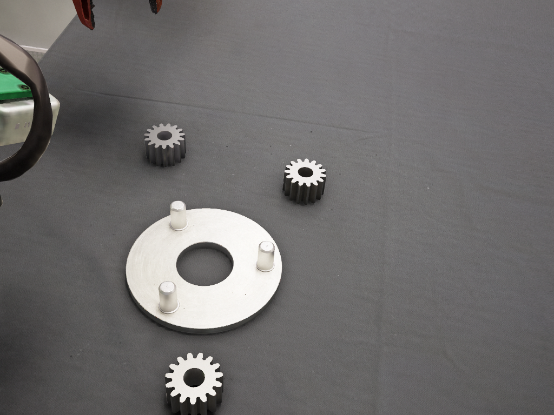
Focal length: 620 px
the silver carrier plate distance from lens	20.8 in
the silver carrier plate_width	5.4 in
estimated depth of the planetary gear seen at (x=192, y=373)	18.1 in
